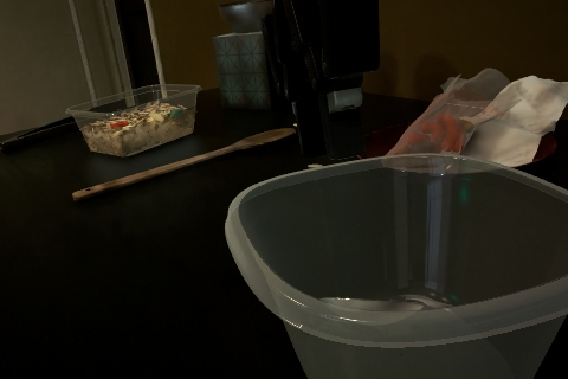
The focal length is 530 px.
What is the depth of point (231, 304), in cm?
35.4
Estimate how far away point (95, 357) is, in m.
0.320
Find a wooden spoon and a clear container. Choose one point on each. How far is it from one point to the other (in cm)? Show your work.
Wooden spoon: at (89, 192), depth ≈ 59.5 cm
Clear container: at (139, 126), depth ≈ 73.8 cm
Gap in the image plane ≈ 9.4 cm
Depth gap = 73.8 − 59.5 = 14.3 cm
Total distance = √(gap in the image plane² + depth gap²) = √(9.4² + 14.3²) = 17.1 cm
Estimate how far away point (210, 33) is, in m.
1.440
